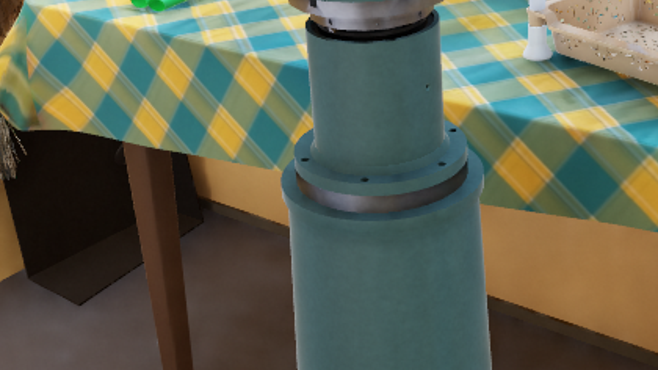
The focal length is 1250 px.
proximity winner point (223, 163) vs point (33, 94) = point (33, 94)
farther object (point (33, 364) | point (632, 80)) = point (33, 364)
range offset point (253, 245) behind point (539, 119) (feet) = 3.8
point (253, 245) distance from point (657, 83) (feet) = 4.0
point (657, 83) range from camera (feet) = 3.9
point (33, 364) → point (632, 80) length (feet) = 3.9
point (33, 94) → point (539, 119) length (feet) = 2.5
